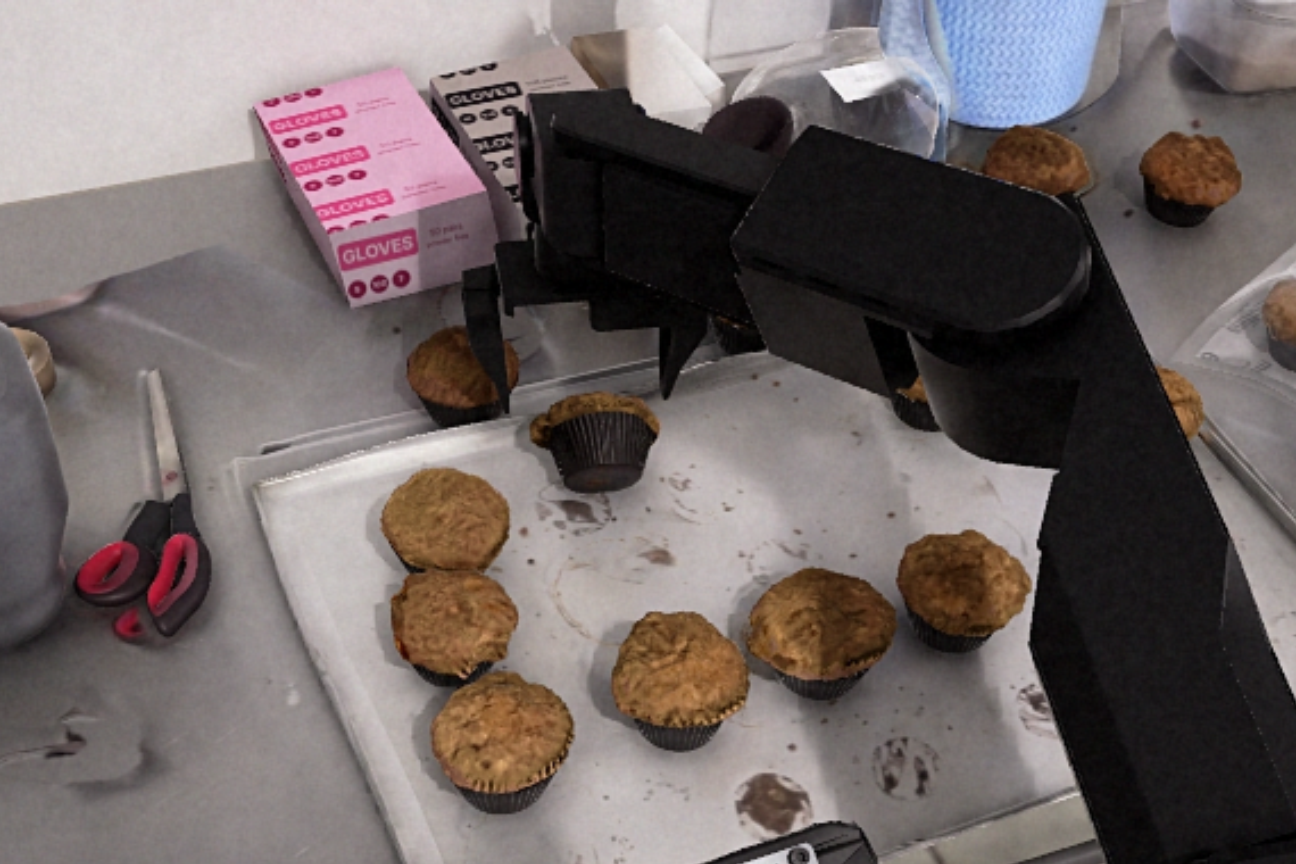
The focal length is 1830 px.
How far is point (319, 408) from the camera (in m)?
1.245
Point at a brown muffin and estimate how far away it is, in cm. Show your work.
Location: (590, 455)
Endpoints: (557, 471), (647, 404)
Size in the image = √((647 - 557)² + (471 - 404)²) = 112 px
Real size ≈ 7.1 cm
Distance from the camera = focal length · real size / size in the image = 1830 · 7.1 / 112 = 116.0 cm
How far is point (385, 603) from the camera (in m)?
1.120
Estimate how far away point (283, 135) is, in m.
1.374
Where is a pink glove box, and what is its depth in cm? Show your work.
Location: (389, 185)
Endpoints: (304, 220), (452, 141)
Size in the image = √((452 - 304)² + (220 - 141)²) = 168 px
Real size ≈ 12.3 cm
Distance from the camera = focal length · real size / size in the image = 1830 · 12.3 / 168 = 134.0 cm
